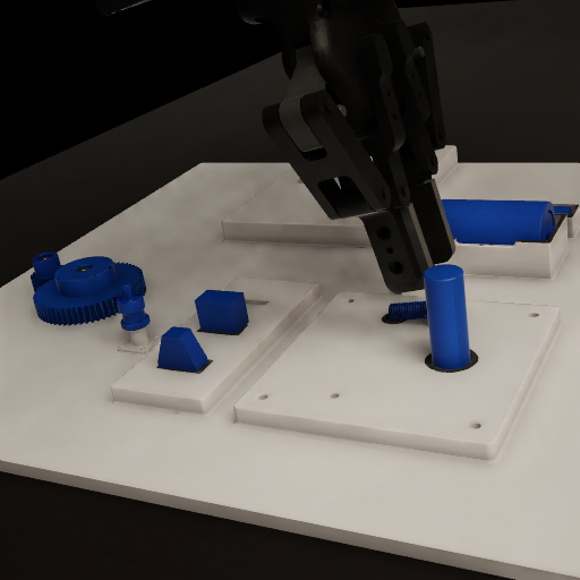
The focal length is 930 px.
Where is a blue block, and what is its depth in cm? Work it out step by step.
Location: (224, 310)
Edges: (197, 311), (246, 311)
Apparent size = 246 - 197 = 49 px
Real size ≈ 2.4 cm
Distance from the camera = focal length * real size / apparent size = 930 * 2.4 / 49 = 45.6 cm
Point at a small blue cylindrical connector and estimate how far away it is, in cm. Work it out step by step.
Location: (128, 309)
Edges: (125, 283), (137, 329)
Apparent size = sqrt((137 - 125)^2 + (329 - 283)^2) = 48 px
Real size ≈ 2.3 cm
Distance from the camera = focal length * real size / apparent size = 930 * 2.3 / 48 = 44.6 cm
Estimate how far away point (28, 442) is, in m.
0.399
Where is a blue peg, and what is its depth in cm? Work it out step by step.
Location: (438, 282)
Edges: (442, 264), (451, 369)
Apparent size = sqrt((451 - 442)^2 + (369 - 264)^2) = 105 px
Real size ≈ 4.4 cm
Distance from the camera = focal length * real size / apparent size = 930 * 4.4 / 105 = 39.0 cm
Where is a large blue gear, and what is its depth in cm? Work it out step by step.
Location: (88, 304)
Edges: (34, 303), (143, 276)
Apparent size = sqrt((143 - 34)^2 + (303 - 276)^2) = 112 px
Real size ≈ 6.2 cm
Distance from the camera = focal length * real size / apparent size = 930 * 6.2 / 112 = 51.5 cm
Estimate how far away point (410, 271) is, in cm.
38.8
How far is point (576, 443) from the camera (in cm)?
33.9
